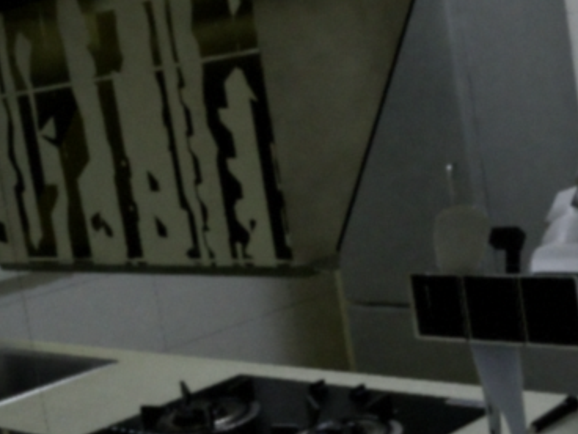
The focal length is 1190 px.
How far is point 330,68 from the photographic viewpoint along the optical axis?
1.74 m

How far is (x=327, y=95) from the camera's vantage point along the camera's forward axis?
5.705ft

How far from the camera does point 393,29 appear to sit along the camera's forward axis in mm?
1840

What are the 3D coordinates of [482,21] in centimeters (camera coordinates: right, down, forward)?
(54.5, -55.0, 330.4)

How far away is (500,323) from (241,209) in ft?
1.54

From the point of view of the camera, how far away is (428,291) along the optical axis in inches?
60.01

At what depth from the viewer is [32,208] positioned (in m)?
2.17

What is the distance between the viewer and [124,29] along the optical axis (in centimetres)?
186.4

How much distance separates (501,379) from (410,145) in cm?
195.6

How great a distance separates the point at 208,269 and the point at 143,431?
1.956ft

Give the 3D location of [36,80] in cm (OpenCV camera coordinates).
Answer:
(-51.3, -27.7, 243.3)

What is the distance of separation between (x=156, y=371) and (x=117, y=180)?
29.23 inches

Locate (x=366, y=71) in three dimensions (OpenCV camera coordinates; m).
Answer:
(0.118, -0.221, 1.797)

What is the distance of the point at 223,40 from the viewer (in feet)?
7.24

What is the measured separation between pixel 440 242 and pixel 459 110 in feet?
5.76

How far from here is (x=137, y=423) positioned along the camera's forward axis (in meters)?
2.41

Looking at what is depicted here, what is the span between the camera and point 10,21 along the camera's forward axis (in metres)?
2.38
